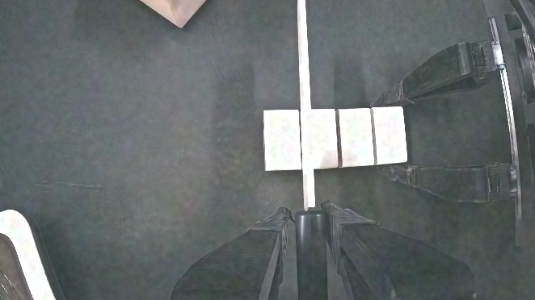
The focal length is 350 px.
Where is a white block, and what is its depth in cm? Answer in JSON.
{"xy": [288, 130], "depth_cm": 21.1}
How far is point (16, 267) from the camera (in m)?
0.170
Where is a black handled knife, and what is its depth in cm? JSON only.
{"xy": [314, 224], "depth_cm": 12.5}
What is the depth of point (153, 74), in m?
0.246
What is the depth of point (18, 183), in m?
0.213
